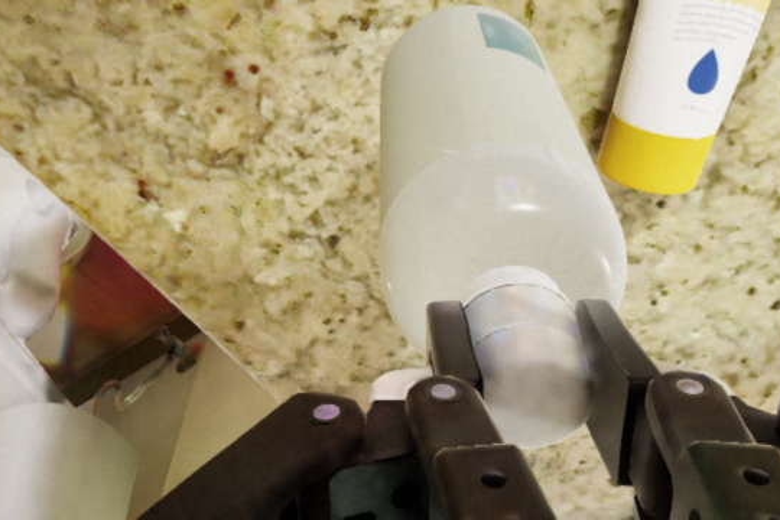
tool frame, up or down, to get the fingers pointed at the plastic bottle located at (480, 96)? up
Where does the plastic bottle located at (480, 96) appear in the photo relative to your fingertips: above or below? Above.
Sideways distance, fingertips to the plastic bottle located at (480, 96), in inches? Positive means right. -0.1
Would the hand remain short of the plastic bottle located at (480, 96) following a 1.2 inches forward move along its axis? Yes.
